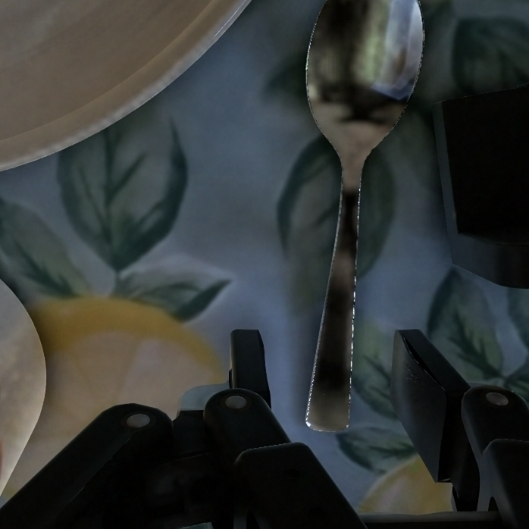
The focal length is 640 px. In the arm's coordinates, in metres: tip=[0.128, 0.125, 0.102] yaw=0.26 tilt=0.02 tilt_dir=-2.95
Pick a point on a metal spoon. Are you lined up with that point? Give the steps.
Metal spoon: pixel (360, 17)
Where the gripper would land: (310, 328)
Error right in the picture ≈ 0.006 m
Error up in the picture ≈ 0.086 m
Picture right, in the arm's axes = (cos(yaw), sin(yaw)) = (cos(0.26), sin(0.26)) = (0.966, 0.257)
Picture up, in the arm's axes = (-sin(yaw), cos(yaw)) = (-0.257, 0.966)
Move = error right × picture right + error up × picture up = 0.006 × (0.966, 0.257) + 0.086 × (-0.257, 0.966) = (-0.016, 0.085) m
New position = tip + move = (0.128, 0.125) + (-0.016, 0.085) = (0.112, 0.210) m
Length of the move = √((-0.016)² + 0.085²) = 0.086 m
Lined up (within 0.02 m)? 0.086 ≥ 0.02, so no
